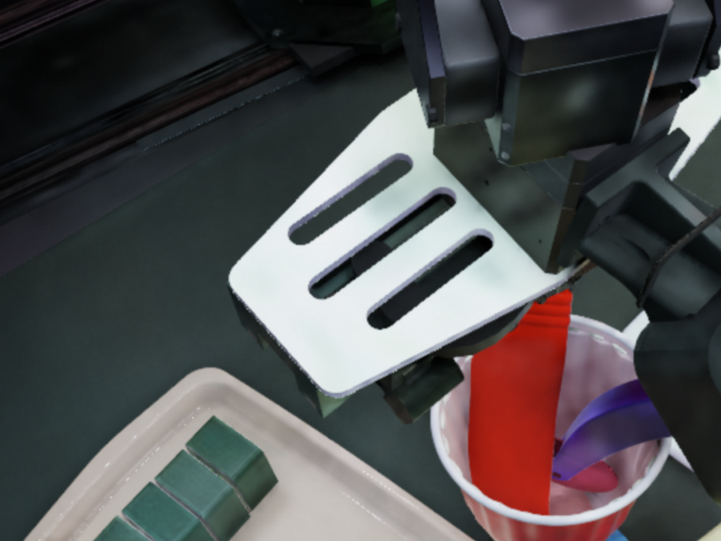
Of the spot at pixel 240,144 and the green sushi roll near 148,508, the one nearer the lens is the green sushi roll near 148,508.
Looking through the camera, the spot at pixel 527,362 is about 41.0 centimeters away.
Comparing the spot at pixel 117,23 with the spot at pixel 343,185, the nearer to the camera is the spot at pixel 343,185.
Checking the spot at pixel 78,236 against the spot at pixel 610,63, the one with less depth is the spot at pixel 610,63.
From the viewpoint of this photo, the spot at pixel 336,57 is 68.2 centimeters away.
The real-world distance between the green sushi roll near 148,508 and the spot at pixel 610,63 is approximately 37.2 centimeters.
